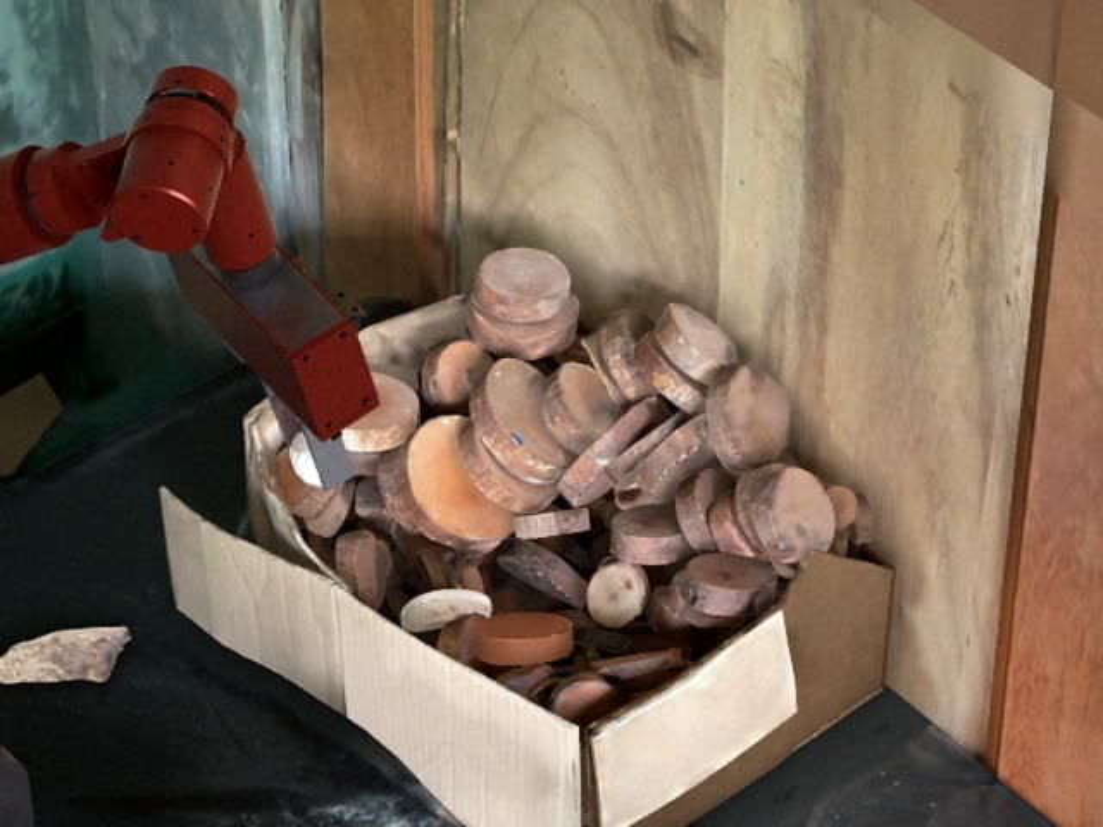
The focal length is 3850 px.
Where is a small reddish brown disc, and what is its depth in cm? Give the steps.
Pixel: (540, 633)
Edges: (474, 642), (572, 635)
Apparent size = sqrt((572 - 474)^2 + (642 - 635)^2) = 98 px
Physical size: about 6.1 cm
Depth = focal length * physical size / apparent size = 3850 * 6.1 / 98 = 239.6 cm
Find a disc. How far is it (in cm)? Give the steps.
Pixel: (712, 578)
Edges: (682, 584), (777, 584)
Apparent size = 777 - 682 = 95 px
Physical size: about 5.8 cm
Depth = focal length * physical size / apparent size = 3850 * 5.8 / 95 = 235.1 cm
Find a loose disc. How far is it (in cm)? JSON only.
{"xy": [736, 435], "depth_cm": 241.0}
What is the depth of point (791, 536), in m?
2.36
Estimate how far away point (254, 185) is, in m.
2.19
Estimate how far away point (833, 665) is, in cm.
244.1
